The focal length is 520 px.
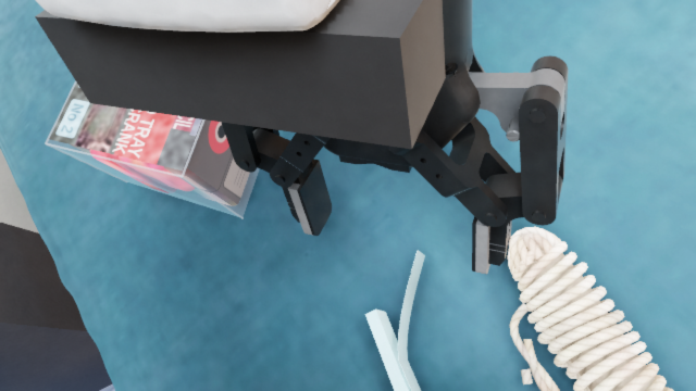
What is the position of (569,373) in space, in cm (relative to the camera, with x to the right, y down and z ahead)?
(10.8, 8.7, 25.5)

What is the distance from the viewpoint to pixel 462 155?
0.20 metres

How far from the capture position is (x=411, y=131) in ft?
0.34

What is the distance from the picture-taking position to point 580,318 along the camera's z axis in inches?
9.77

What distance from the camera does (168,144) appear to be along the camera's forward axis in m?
0.31

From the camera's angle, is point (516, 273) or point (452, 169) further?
point (516, 273)

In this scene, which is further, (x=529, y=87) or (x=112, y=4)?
(x=529, y=87)

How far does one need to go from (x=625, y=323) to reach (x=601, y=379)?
0.03m

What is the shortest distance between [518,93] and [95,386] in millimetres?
721

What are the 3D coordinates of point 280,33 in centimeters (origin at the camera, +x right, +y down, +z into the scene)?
(-1.3, -3.0, 9.7)

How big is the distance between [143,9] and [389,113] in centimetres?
4.8

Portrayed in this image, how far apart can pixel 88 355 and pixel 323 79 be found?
64.9 centimetres

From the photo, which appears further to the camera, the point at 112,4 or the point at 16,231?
the point at 16,231

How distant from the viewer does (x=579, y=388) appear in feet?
0.82

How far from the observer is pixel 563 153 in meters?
0.20

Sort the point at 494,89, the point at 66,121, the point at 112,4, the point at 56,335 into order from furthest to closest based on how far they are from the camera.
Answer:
the point at 56,335 > the point at 66,121 > the point at 494,89 > the point at 112,4

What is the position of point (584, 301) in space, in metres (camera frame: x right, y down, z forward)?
(0.114, 0.051, 0.251)

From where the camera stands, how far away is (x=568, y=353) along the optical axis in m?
0.25

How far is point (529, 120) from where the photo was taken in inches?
6.64

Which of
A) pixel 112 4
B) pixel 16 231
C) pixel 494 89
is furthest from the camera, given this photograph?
pixel 16 231

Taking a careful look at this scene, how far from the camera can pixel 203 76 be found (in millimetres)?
114

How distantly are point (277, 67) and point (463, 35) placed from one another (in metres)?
0.08

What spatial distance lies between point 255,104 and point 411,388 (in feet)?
0.71
